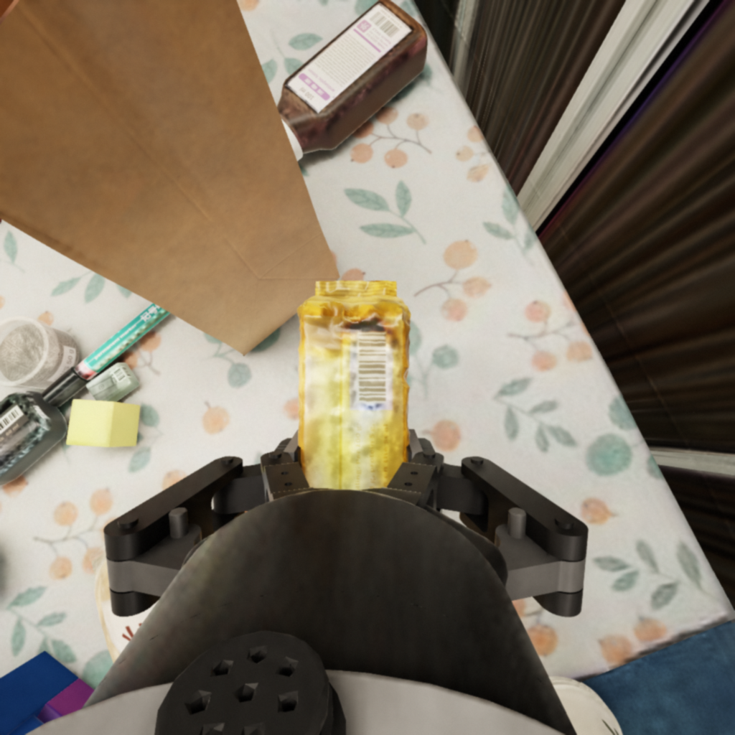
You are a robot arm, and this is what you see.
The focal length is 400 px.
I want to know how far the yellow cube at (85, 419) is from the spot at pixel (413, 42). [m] About 0.413 m.
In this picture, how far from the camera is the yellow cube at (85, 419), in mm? 311 mm.
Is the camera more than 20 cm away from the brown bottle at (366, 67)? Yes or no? Yes.
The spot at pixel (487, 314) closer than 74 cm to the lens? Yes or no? Yes.
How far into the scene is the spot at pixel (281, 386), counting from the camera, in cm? It's 34.2 cm away.
